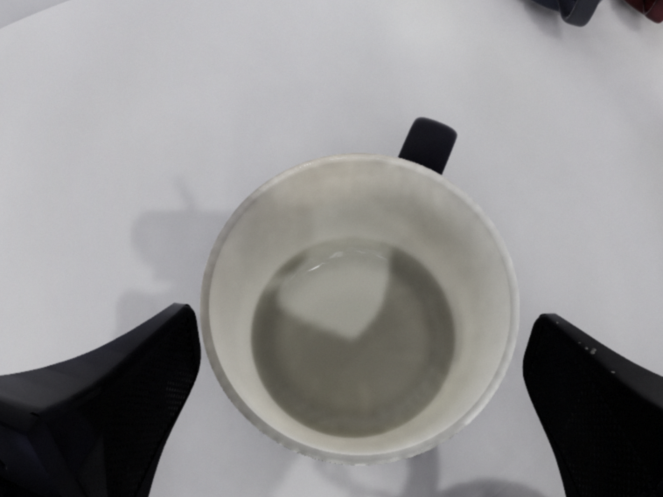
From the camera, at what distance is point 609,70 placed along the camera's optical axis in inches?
9.46

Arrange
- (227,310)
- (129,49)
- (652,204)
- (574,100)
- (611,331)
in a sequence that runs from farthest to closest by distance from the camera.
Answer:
(129,49) > (574,100) > (652,204) > (611,331) > (227,310)

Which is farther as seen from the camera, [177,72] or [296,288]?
[177,72]

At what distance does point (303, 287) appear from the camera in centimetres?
19.0

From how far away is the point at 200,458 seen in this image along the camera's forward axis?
171mm

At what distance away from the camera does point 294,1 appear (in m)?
0.261

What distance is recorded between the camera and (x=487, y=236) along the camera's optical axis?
0.110 metres

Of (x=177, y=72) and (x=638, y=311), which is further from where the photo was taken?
(x=177, y=72)

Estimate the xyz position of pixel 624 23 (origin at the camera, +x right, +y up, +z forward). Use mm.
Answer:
(244, 186, 259)

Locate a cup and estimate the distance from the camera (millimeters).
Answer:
(377, 330), 183 millimeters

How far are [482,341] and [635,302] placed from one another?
13.0 cm

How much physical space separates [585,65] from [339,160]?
239mm

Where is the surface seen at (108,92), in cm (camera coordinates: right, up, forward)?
(-14.8, 10.1, 24.0)

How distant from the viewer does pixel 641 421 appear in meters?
0.060

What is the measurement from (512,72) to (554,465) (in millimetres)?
228

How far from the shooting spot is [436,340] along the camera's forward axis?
0.180 meters

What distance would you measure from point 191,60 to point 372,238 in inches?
6.65

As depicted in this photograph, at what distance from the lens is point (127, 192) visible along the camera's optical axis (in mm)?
215
